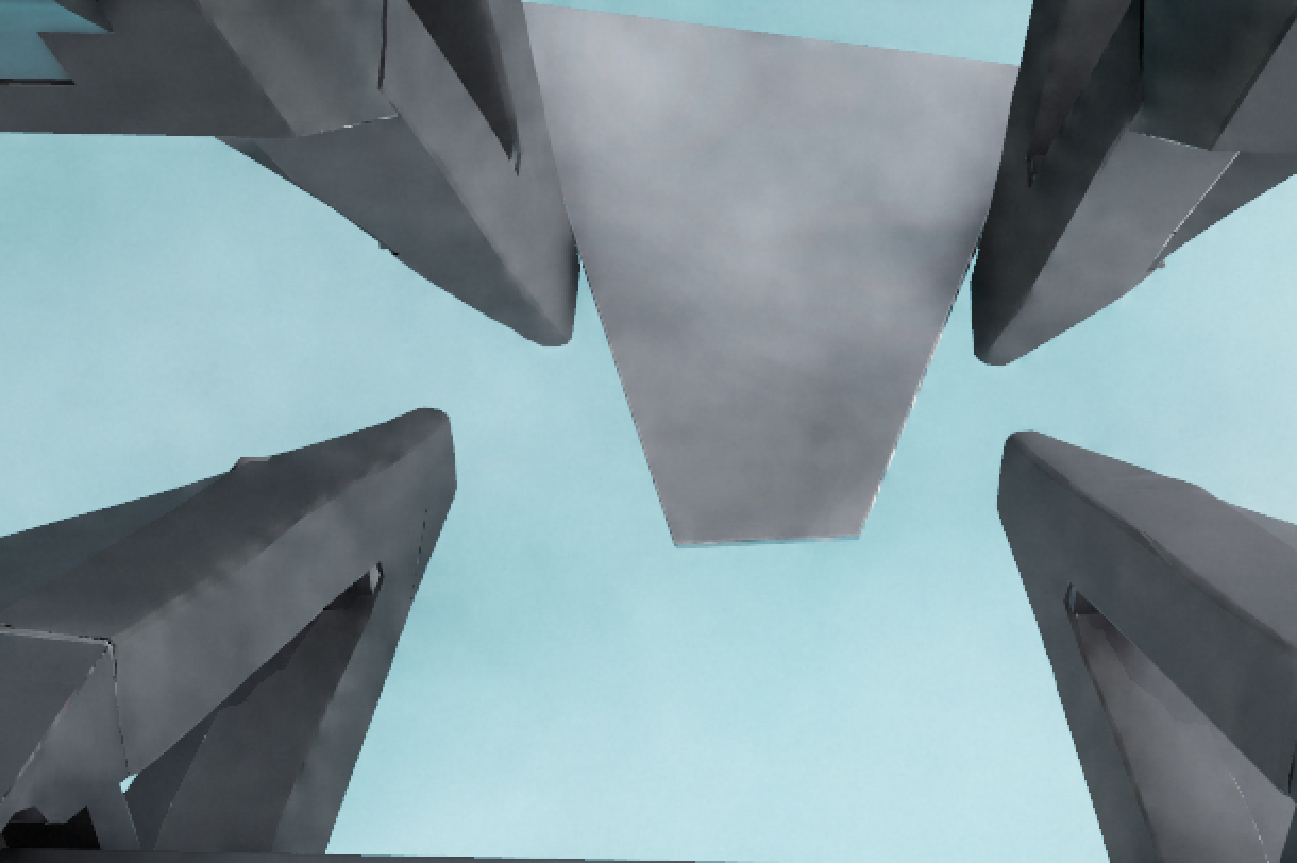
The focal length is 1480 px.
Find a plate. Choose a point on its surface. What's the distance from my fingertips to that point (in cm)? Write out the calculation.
Where the fingertips would meet: at (728, 451), depth ≈ 16.5 cm
Plate: at (775, 268), depth ≈ 16.9 cm
Ahead = object depth - fingertip depth = 16.9 - 16.5 = 0.4 cm
Right of the fingertips ≈ 0.5 cm
Down from the fingertips ≈ -2.1 cm
Straight-line distance = √(ahead² + right² + down²) = √(0.4² + 0.5² + (-2.1)²) = 2.2 cm
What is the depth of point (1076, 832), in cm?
23.9
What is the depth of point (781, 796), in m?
0.241
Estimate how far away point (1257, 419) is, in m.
0.252
